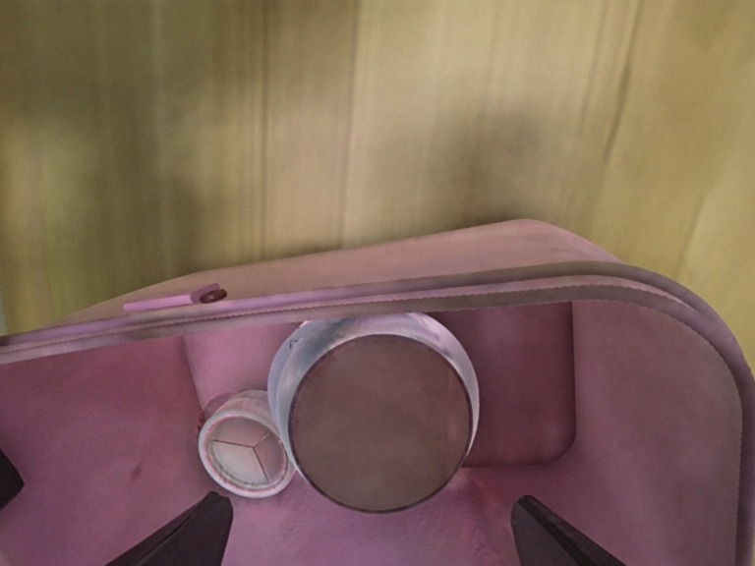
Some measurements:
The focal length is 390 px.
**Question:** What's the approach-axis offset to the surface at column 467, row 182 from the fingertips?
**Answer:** 9 centimetres

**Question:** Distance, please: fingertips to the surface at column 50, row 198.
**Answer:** 20 centimetres

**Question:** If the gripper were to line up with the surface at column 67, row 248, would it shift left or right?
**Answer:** Left

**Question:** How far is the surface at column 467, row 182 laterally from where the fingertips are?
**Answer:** Right: 4 centimetres

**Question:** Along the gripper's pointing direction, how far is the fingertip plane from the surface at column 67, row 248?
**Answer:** 11 centimetres

